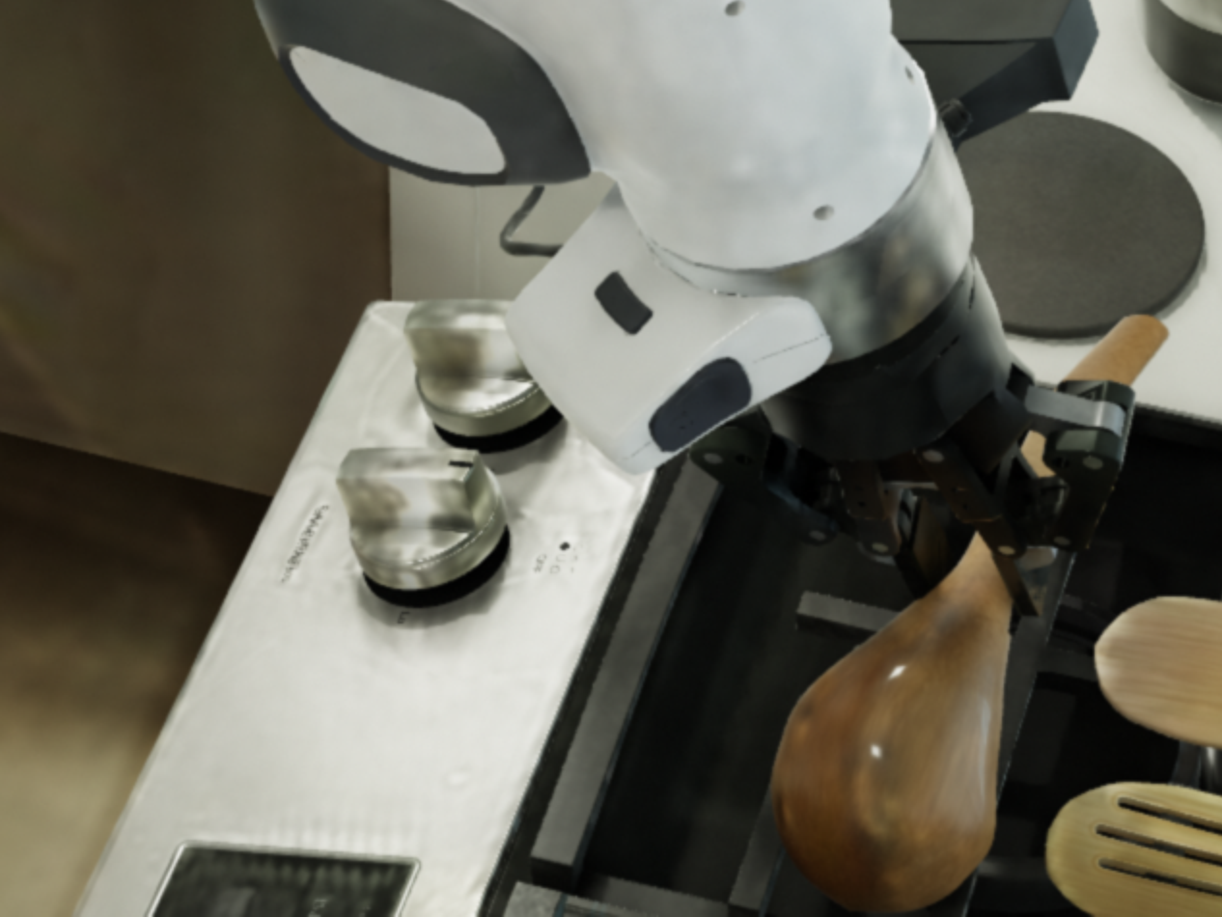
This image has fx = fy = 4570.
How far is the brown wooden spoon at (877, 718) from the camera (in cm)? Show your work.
Real span ≈ 6.4 cm
Edge pixels: (791, 712), (1001, 729)
Span in the image = √((1001 − 791)² + (729 − 712)²) = 211 px
Depth = focal length × real span ÷ span in the image = 4570 × 6.4 ÷ 211 = 138.6 cm
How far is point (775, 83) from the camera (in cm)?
117.2
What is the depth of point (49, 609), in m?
2.674
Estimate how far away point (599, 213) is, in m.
1.274
